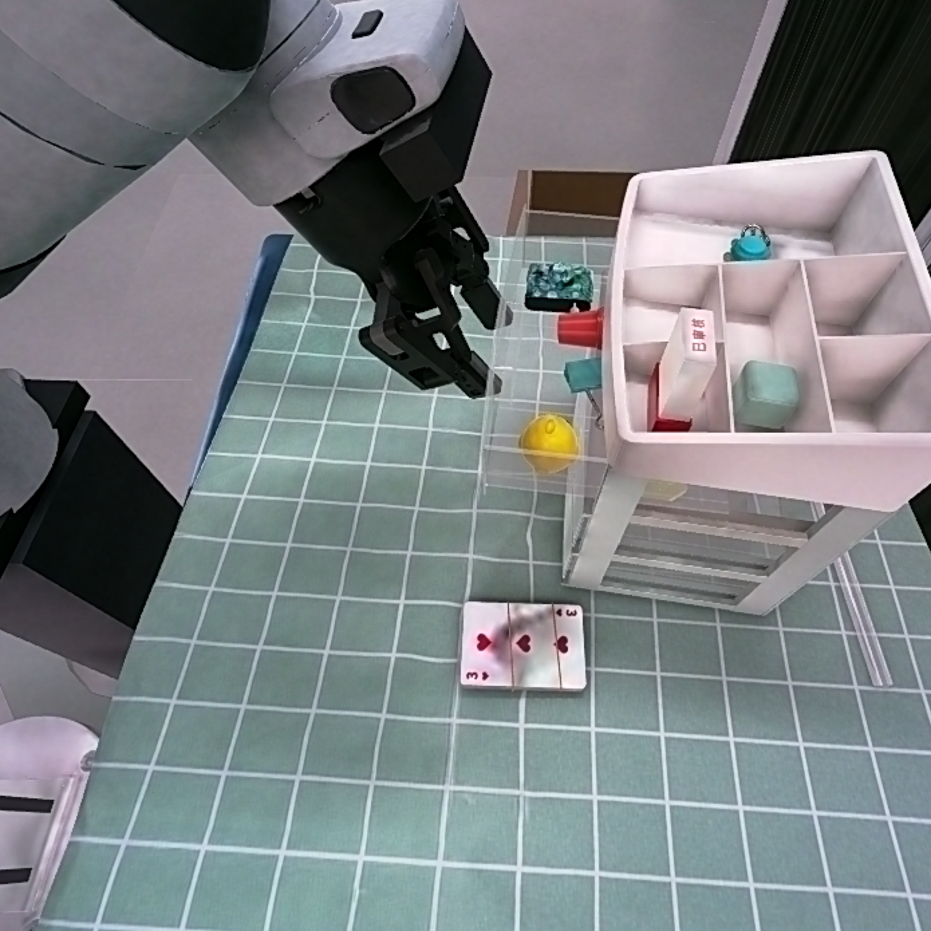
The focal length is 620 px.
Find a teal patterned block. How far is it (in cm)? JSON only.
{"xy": [563, 290], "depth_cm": 43.1}
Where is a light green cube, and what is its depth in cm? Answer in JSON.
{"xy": [776, 398], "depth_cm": 30.5}
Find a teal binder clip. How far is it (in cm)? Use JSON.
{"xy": [582, 381], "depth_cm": 40.1}
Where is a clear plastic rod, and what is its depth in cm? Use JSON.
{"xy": [876, 673], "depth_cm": 42.7}
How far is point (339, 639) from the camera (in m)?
0.434
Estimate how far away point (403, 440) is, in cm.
52.8
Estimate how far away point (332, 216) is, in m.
0.291
